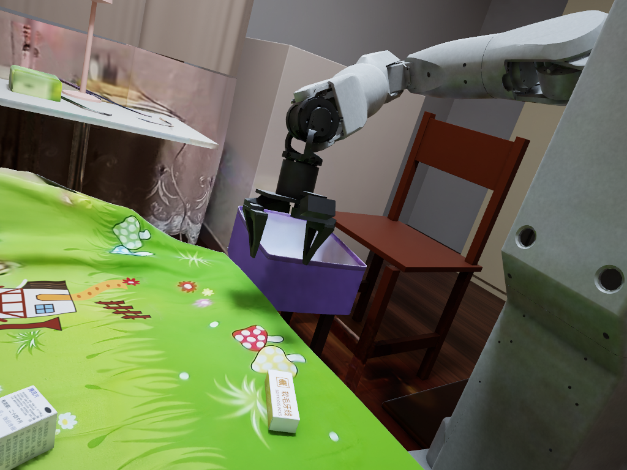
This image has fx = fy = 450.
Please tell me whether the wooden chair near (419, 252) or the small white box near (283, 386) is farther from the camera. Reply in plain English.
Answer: Ranking the wooden chair near (419, 252) and the small white box near (283, 386) by depth, the farther comes out as the wooden chair.
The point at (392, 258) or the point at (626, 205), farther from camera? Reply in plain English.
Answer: Between the point at (392, 258) and the point at (626, 205), the more distant from the lens is the point at (392, 258).
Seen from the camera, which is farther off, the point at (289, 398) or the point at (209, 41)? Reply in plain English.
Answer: As for the point at (289, 398) and the point at (209, 41), the farther away is the point at (209, 41).
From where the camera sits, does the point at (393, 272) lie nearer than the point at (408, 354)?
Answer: yes
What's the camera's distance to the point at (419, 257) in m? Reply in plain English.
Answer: The depth at the point at (419, 257) is 1.54 m.
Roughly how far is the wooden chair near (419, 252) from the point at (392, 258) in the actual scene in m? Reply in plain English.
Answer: In the real scene, the wooden chair near (419, 252) and the point at (392, 258) are separated by 0.20 m, point to point.
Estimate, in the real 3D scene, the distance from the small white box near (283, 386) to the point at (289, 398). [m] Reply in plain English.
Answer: Measured point to point, the small white box near (283, 386) and the point at (289, 398) are 0.02 m apart.
